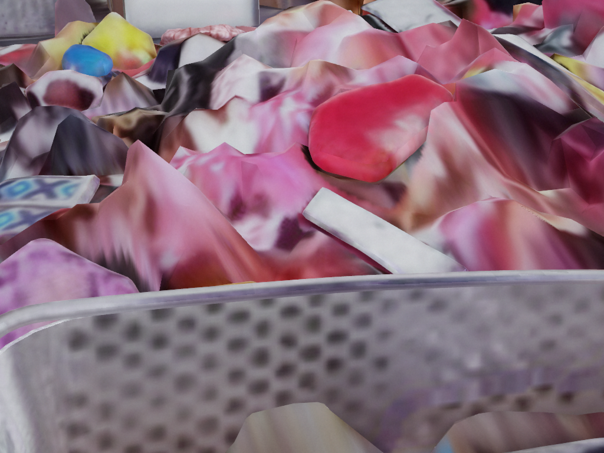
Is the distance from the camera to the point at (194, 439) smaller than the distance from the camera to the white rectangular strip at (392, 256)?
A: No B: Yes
B: Yes
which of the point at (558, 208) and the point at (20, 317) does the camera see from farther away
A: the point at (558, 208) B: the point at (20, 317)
A: the point at (558, 208)
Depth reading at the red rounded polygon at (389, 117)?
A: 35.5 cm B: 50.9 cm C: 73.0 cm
B: 50.9 cm
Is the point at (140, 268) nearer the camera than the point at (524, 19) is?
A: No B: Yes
B: Yes
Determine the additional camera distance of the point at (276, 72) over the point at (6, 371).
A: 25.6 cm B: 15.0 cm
A: 25.6 cm
